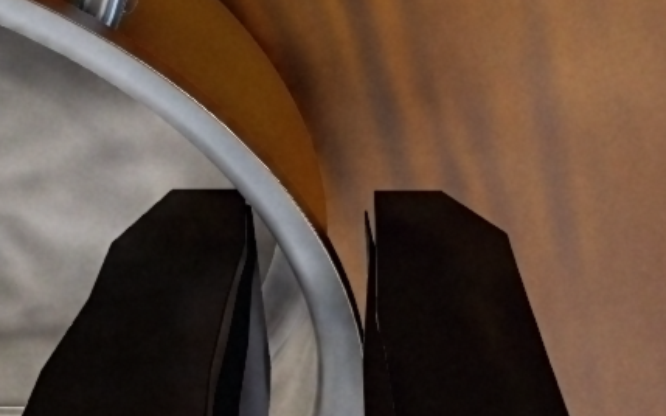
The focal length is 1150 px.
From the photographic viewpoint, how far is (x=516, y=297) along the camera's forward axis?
9.9 centimetres

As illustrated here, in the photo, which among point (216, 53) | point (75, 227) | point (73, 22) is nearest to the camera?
point (73, 22)

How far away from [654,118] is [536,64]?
16mm

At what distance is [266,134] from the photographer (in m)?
0.111

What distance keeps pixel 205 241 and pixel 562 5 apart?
0.152ft

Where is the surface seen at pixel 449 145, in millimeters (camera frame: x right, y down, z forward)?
(14, -7, 134)

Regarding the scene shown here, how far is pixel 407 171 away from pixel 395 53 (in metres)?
0.017

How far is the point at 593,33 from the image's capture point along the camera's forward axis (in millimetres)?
124

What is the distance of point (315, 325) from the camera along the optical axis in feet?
0.362

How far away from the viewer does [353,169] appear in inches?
5.38

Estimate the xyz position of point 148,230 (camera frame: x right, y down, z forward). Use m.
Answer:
(-0.017, 0.002, 0.109)

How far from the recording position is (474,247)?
0.344 feet

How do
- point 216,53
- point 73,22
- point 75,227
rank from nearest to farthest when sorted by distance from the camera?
point 73,22 < point 216,53 < point 75,227

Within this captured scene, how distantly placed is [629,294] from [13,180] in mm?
79

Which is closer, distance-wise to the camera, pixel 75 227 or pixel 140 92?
pixel 140 92

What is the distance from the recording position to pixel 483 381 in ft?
0.300

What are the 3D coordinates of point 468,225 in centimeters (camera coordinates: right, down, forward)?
(1.3, 0.2, 10.7)

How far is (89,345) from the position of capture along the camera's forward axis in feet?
0.313

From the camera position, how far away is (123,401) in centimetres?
9.1

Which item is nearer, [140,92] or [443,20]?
[140,92]

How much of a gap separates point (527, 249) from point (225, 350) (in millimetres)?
57

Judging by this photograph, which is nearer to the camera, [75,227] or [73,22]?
[73,22]
